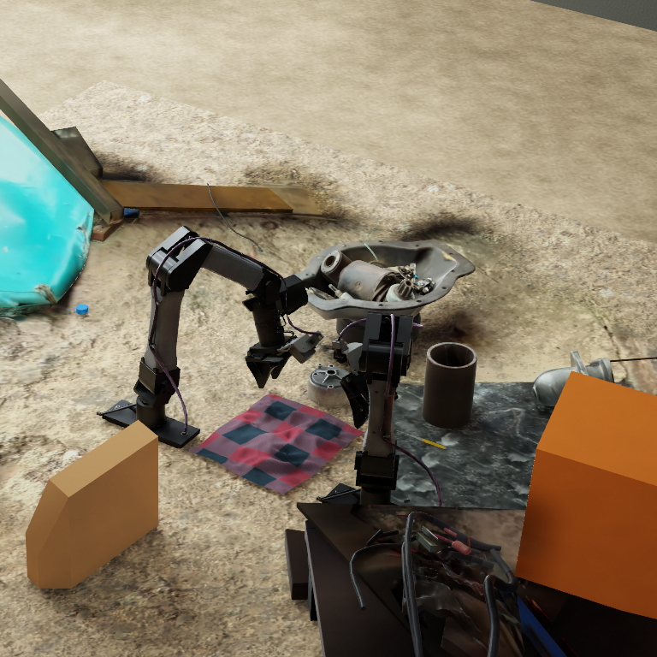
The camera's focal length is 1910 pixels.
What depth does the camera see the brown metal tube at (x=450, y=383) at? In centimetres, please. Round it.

415 cm

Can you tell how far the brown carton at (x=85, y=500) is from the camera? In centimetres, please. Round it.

361 cm

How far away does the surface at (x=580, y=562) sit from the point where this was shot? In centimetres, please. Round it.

348 cm

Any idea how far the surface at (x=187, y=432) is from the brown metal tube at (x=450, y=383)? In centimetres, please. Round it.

58 cm

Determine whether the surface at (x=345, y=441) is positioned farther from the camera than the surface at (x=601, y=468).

Yep

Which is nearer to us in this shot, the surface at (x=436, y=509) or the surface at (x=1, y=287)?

The surface at (x=436, y=509)

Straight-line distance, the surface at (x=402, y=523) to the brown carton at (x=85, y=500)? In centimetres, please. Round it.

61 cm

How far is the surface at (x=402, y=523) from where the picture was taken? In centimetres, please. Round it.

369 cm

